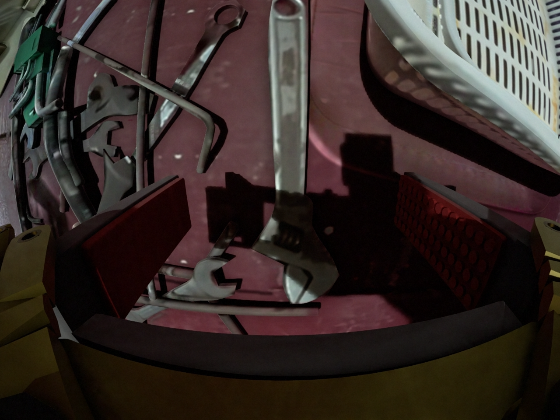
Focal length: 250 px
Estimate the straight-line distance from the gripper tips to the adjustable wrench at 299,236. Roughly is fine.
Around 4 centimetres, I'd say.
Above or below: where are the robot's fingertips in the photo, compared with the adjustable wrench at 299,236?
In the photo, the robot's fingertips are above the adjustable wrench at 299,236.
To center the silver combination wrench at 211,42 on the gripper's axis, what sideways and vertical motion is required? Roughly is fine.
In the gripper's frame, pointing the fingers straight at the silver combination wrench at 211,42 calls for a shift of 5 centimetres left and 8 centimetres up.
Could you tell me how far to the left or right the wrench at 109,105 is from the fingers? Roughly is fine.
Looks like 12 centimetres left.
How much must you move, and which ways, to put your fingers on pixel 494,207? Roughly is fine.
16 centimetres right, 2 centimetres down and 3 centimetres forward in the hand's frame.
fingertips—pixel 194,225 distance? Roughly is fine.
Around 8 centimetres, I'd say.
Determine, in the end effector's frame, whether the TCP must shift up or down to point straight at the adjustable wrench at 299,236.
To aim directly at the adjustable wrench at 299,236, the end effector must shift, in its own frame, down.
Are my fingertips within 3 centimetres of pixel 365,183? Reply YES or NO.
NO.
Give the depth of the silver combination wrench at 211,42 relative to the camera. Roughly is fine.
The camera is 12 centimetres from the silver combination wrench at 211,42.
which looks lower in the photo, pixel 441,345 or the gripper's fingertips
In the photo, pixel 441,345 appears lower than the gripper's fingertips.
